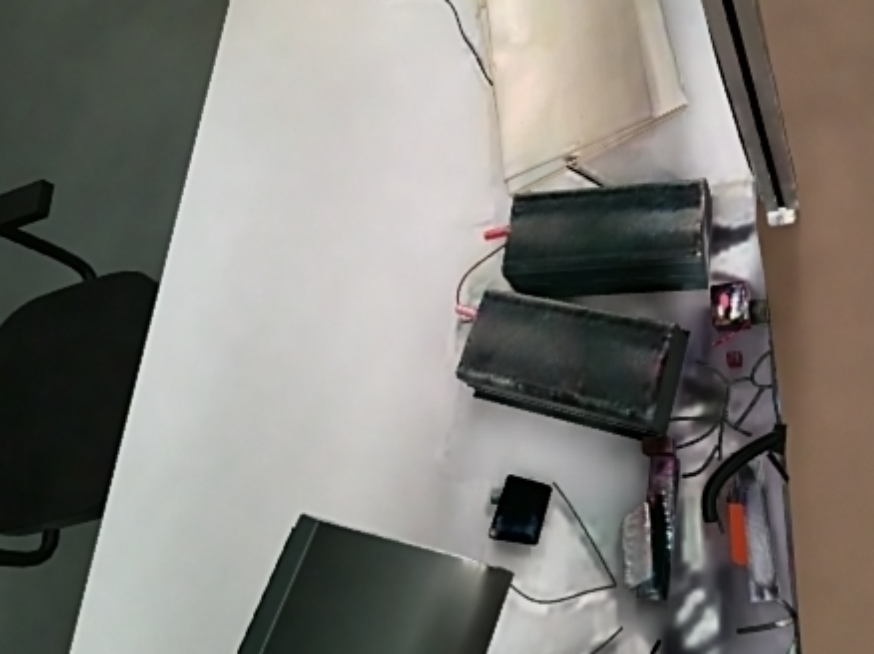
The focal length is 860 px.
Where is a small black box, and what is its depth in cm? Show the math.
Location: (523, 505)
Edge pixels: (512, 542), (529, 478)
Size in pixels = √((529 − 512)² + (542 − 478)²) = 66 px
Actual size ≈ 7.0 cm
Distance from the camera = focal length × actual size / size in pixels = 860 × 7.0 / 66 = 91.2 cm
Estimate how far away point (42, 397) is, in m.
1.640
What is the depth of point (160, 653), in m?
1.052
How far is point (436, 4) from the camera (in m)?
1.360
